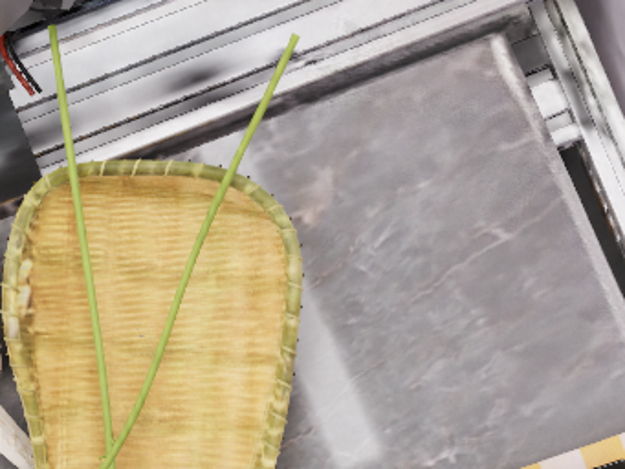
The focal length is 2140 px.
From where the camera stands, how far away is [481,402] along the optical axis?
1.280m

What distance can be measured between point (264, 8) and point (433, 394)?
256 mm

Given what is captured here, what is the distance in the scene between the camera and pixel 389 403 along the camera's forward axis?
4.186ft

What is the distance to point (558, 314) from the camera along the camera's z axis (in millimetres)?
1292

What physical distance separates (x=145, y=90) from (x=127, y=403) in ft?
0.622

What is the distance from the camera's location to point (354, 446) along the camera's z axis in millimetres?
1271

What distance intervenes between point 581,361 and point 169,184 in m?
0.269

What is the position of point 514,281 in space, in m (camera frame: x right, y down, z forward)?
(0.121, 0.028, 1.293)

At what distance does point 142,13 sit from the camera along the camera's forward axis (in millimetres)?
1308

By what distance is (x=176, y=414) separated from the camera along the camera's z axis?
126.2 cm

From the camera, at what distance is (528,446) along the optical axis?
1.279 metres

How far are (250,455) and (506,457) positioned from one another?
0.509 feet

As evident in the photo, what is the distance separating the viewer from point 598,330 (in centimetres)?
129.2

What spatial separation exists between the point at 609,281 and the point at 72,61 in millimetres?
350

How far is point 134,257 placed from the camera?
4.182 ft

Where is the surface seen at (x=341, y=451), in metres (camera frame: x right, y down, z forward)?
(0.017, 0.129, 1.270)

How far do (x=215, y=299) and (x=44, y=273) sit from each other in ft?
0.335

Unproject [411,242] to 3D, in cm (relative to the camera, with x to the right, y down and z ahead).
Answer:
(6.0, 0.5, 129.1)
